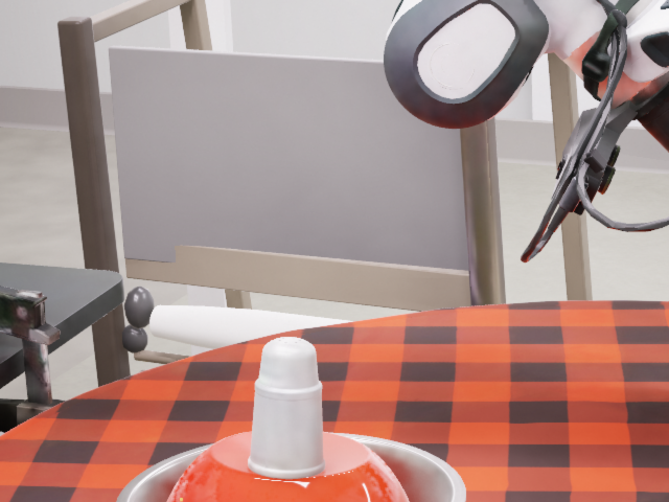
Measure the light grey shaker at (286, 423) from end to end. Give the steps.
Real size ≈ 7.7 cm
Edges: (286, 336), (286, 478)
Size in pixels = 478 - 336 = 142 px
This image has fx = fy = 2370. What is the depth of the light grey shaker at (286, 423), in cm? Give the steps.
Distance = focal length × real size / size in pixels = 2370 × 7.7 / 142 = 128.5 cm
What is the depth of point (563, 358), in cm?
175.2
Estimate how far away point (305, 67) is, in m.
2.62
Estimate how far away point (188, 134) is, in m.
2.71
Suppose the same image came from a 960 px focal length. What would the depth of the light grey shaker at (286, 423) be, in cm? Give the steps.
Distance = focal length × real size / size in pixels = 960 × 7.7 / 142 = 52.1 cm
